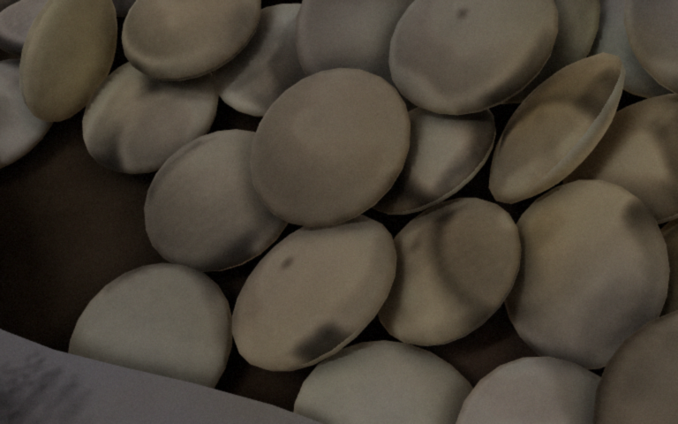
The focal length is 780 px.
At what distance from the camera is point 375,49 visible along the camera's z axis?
0.215 metres

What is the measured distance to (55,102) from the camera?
0.773ft

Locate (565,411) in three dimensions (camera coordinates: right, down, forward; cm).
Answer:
(4.6, 4.0, 15.8)

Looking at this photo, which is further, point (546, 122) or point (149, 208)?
point (149, 208)

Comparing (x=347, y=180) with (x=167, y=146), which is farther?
(x=167, y=146)

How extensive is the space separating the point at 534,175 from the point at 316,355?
6.4 cm

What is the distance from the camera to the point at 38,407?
0.170m

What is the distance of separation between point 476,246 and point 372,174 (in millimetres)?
31

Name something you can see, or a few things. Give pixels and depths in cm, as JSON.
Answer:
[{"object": "round security tag", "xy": [342, 154], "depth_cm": 19.1}]

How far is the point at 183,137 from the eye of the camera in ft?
0.752

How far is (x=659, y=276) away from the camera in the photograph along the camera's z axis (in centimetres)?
16.0

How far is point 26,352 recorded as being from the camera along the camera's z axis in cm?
17.8

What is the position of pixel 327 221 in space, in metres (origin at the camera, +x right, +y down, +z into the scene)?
(-0.003, 0.002, 0.193)

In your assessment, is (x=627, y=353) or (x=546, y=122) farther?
(x=546, y=122)

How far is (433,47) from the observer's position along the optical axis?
19.7 centimetres

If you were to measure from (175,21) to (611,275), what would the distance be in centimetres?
14.0

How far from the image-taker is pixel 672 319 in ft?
0.494

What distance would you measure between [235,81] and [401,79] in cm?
5.6
